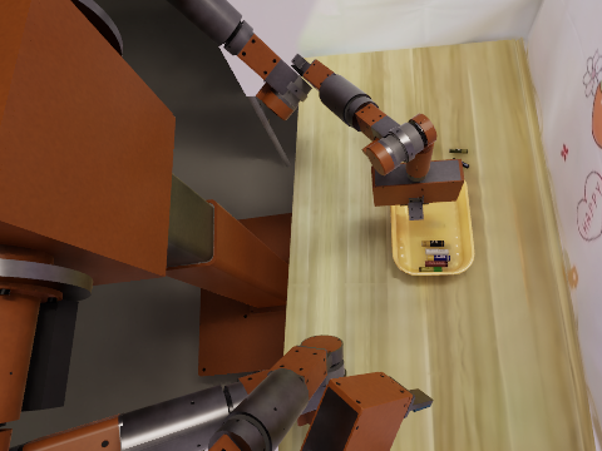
Would you say the point at <428, 239> sits under 40 inches away from the camera?
A) No B) Yes
B
How far off is the point at <0, 311> from whoever took this picture?
A) 64.6 inches B) 24.2 inches C) 39.6 inches D) 14.8 inches
D
What distance separates the point at <191, 181> from the camera?
A) 35.1 inches B) 76.6 inches
B
